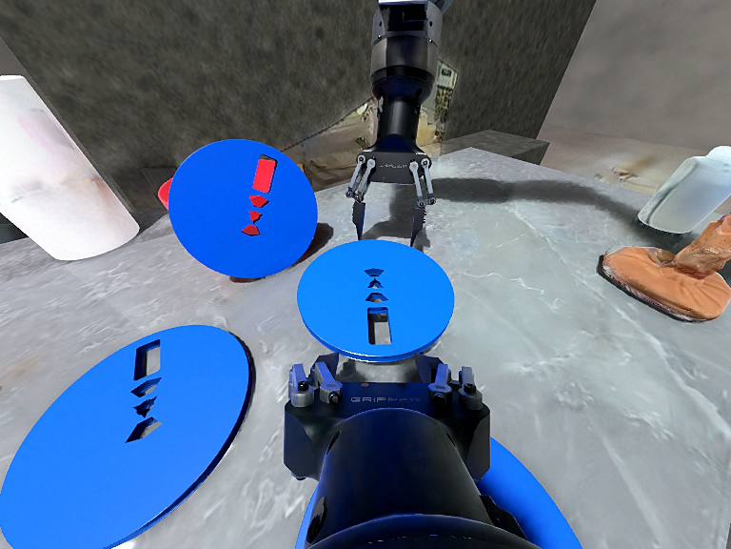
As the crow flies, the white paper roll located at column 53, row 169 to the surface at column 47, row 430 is 346 mm.
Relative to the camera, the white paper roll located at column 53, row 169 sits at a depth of 326 mm.
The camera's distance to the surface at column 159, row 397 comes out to 219 mm.
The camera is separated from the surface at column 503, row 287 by 334 mm.
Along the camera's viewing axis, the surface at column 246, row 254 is 322 mm out.
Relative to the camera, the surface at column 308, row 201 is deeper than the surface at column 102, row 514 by 181 mm.
